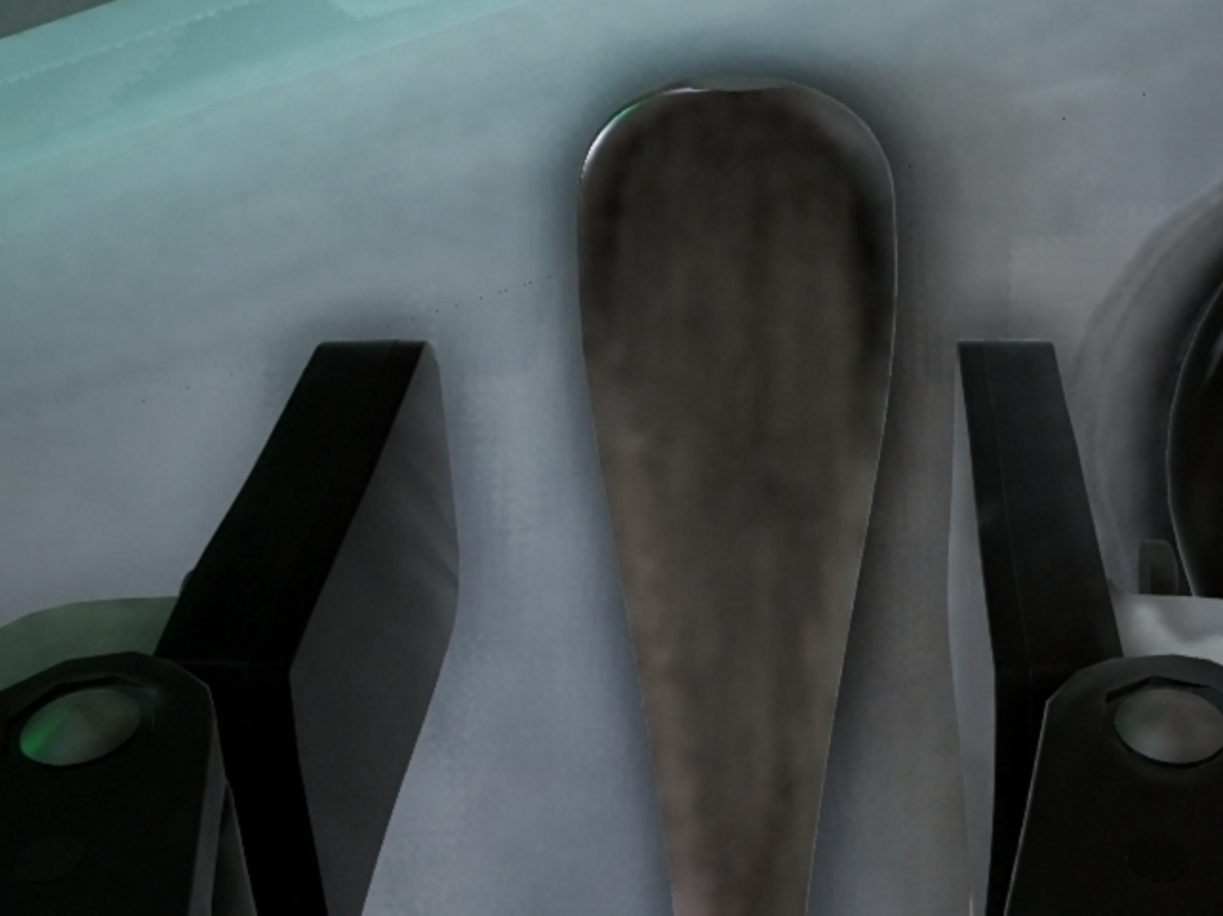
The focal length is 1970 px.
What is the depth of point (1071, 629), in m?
0.10
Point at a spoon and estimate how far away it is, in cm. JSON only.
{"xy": [761, 345], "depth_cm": 14.0}
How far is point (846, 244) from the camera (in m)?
0.14
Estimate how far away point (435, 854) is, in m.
0.17
